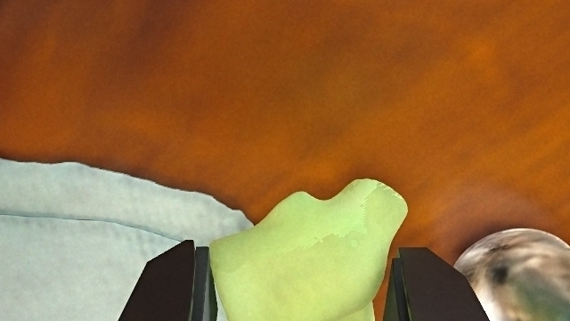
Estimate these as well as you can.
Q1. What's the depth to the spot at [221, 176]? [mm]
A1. 160

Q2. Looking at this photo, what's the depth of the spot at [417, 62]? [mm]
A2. 146

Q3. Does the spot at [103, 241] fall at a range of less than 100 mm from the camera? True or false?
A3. False.

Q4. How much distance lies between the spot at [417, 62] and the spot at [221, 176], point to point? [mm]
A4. 55

